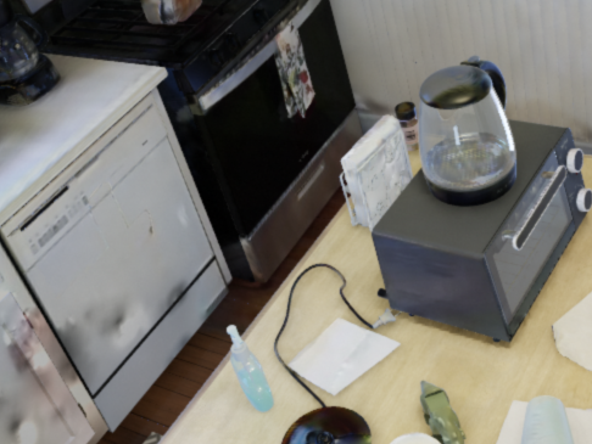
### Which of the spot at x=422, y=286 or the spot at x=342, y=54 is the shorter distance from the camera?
the spot at x=422, y=286

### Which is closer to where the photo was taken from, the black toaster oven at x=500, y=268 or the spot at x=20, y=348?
the black toaster oven at x=500, y=268

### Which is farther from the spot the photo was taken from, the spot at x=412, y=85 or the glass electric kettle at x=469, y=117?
the spot at x=412, y=85

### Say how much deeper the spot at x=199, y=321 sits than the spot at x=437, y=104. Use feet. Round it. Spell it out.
five feet

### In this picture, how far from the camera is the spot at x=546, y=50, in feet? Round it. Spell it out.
ten feet

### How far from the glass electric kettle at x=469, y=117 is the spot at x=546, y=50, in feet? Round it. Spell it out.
five feet

